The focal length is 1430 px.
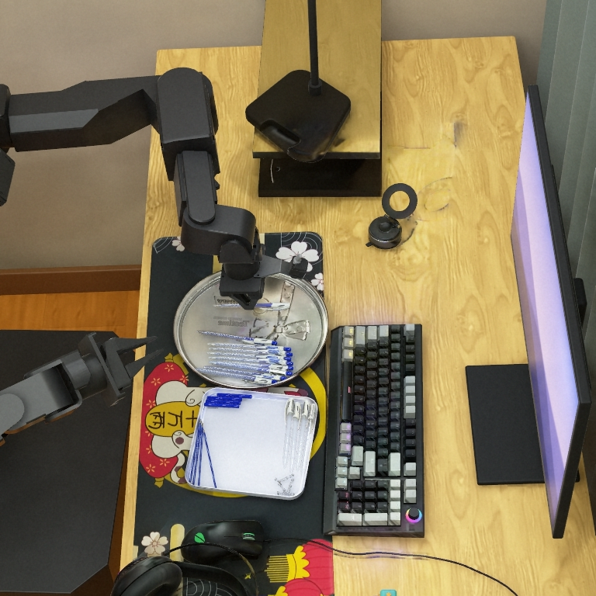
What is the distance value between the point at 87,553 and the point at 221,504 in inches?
23.99

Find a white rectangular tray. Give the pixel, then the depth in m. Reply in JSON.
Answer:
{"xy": [258, 445], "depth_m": 2.215}

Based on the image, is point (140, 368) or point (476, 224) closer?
point (140, 368)

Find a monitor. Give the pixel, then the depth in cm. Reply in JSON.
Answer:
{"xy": [508, 434], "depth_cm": 220.3}

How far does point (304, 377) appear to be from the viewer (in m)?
2.29

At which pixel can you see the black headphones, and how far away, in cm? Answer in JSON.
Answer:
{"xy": [152, 577], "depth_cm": 196.1}

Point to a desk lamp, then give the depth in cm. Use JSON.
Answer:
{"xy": [282, 112], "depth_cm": 247.5}

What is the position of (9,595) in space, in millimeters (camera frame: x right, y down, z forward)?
(-533, 550, 2639)

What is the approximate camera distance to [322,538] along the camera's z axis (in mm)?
2112

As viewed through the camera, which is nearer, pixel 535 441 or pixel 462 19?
pixel 535 441

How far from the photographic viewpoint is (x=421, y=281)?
2413mm

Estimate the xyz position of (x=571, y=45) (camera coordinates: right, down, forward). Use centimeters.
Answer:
(47.3, -43.7, 247.2)

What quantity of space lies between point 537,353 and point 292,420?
423 mm

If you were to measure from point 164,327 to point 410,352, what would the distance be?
1.352ft

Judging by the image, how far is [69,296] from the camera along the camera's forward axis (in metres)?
3.39

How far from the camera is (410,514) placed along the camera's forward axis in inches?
82.42

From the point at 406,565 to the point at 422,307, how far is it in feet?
1.57

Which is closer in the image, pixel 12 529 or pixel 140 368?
pixel 140 368

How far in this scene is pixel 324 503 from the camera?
2.14 metres

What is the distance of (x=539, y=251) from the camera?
1975 millimetres

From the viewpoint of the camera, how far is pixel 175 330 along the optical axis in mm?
2355

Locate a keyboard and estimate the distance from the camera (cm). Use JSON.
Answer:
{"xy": [371, 487], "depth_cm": 212.7}

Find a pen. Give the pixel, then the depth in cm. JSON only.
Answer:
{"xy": [267, 381], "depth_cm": 227.9}
